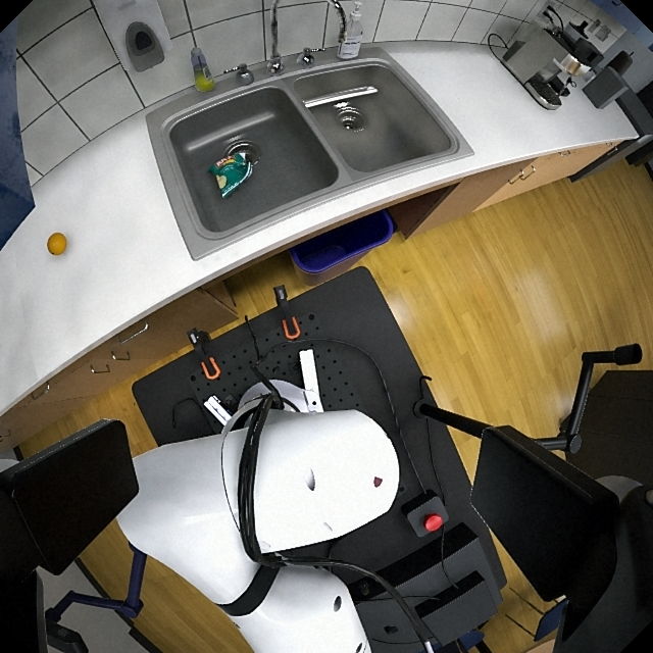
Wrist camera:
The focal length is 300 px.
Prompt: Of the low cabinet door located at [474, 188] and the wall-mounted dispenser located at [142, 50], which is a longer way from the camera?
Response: the low cabinet door

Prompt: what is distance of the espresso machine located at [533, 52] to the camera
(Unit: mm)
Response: 640 mm

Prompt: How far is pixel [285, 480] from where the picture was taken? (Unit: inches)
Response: 7.2 in

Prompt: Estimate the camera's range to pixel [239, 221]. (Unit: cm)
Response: 75.5 cm

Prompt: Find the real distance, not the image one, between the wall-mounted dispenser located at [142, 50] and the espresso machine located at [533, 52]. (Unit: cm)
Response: 135.3 cm

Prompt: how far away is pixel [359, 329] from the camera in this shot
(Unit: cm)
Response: 63.5 cm

